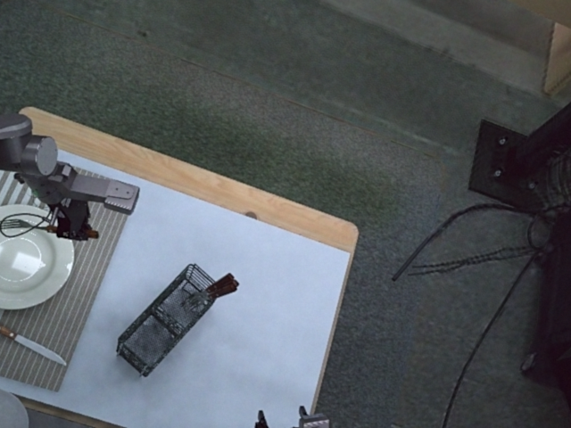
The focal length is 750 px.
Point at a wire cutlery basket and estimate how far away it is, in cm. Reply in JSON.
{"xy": [161, 298], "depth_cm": 147.8}
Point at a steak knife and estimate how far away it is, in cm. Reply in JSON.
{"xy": [25, 341], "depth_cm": 144.1}
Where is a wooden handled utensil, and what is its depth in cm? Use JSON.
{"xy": [226, 289], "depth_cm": 140.4}
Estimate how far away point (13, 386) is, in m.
1.414
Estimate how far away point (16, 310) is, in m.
1.461
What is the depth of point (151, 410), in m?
1.472
